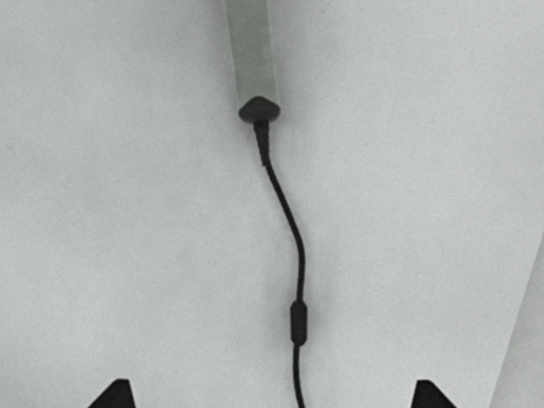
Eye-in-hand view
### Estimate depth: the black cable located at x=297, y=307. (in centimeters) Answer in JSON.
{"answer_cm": 30.1}

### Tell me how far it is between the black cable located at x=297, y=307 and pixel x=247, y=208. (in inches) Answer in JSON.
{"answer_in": 3.3}

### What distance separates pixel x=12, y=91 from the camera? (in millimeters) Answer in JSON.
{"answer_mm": 320}

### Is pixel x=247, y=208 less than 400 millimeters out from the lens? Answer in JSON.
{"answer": true}

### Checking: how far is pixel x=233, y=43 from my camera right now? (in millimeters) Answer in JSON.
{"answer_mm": 265}

